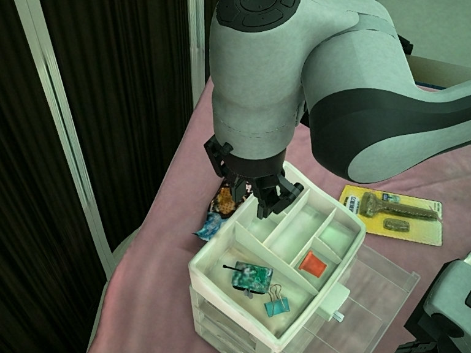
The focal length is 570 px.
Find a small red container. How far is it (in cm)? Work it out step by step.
Location: (313, 266)
Edge pixels: (304, 259), (323, 271)
Size in pixels = sqrt((323 - 304)^2 + (271 - 259)^2) = 22 px
True size ≈ 3.0 cm
Depth = focal length * true size / size in pixels = 570 * 3.0 / 22 = 77.7 cm
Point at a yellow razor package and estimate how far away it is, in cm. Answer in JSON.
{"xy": [392, 222], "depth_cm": 102.7}
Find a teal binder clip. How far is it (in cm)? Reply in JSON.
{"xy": [282, 303], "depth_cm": 73.7}
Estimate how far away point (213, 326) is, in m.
0.859
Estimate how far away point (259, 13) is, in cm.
46.5
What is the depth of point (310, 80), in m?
0.509
